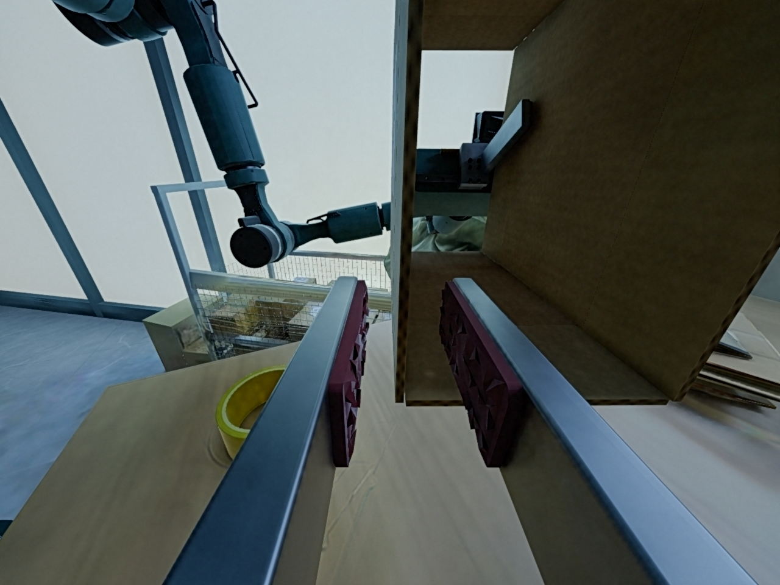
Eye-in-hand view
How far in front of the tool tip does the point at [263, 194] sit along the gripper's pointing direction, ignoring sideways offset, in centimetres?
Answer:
About 36.3 centimetres
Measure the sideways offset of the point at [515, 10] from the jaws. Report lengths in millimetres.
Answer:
Right by 71 millimetres
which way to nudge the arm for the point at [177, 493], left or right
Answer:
Left
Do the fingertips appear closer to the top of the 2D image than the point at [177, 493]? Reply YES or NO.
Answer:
YES
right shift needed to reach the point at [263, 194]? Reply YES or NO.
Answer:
NO
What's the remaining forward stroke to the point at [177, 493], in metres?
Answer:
About 0.067 metres
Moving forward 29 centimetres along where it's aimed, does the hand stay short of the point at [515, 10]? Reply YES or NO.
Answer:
NO
